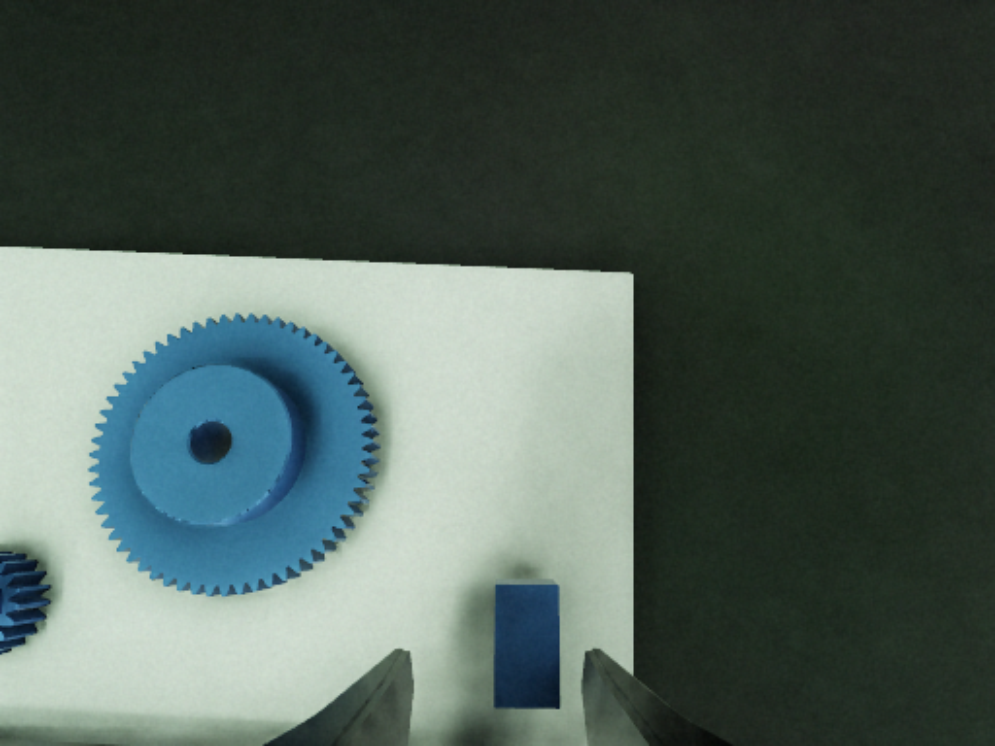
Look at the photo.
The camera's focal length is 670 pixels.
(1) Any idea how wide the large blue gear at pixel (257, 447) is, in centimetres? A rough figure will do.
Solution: 6 cm
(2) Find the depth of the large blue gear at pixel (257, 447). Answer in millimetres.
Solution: 136 mm
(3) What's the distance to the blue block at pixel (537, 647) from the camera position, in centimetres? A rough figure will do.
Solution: 12 cm
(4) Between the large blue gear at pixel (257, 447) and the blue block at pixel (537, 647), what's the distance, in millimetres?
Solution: 68 mm
